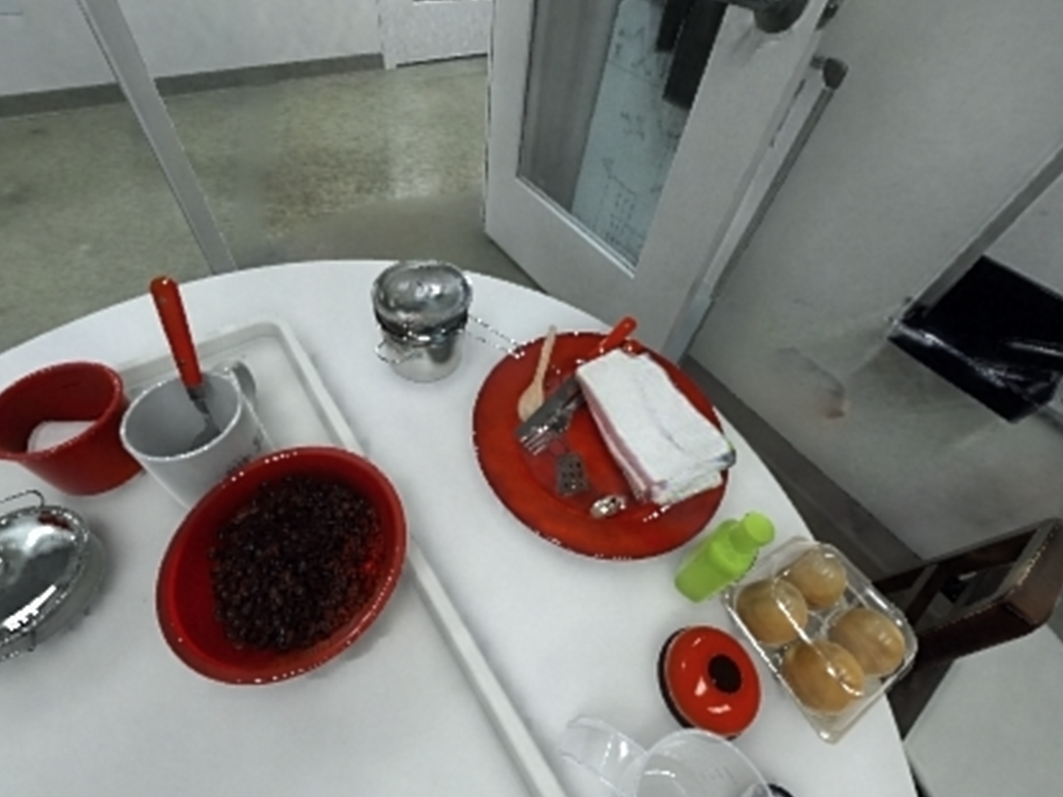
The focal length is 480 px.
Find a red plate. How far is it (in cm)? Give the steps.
Position in the image: (502, 471)
Endpoints: (479, 391), (687, 543)
Span in pixels = √((687 − 479)² + (543 − 391)²) = 258 px
True span ≈ 23.8 cm
Distance = focal length × true span ÷ span in pixels = 480 × 23.8 ÷ 258 = 44.3 cm
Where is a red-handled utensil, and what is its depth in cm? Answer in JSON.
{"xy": [164, 292], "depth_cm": 35.0}
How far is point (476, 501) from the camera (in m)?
0.442
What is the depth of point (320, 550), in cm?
37.0
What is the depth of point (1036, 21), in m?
0.669
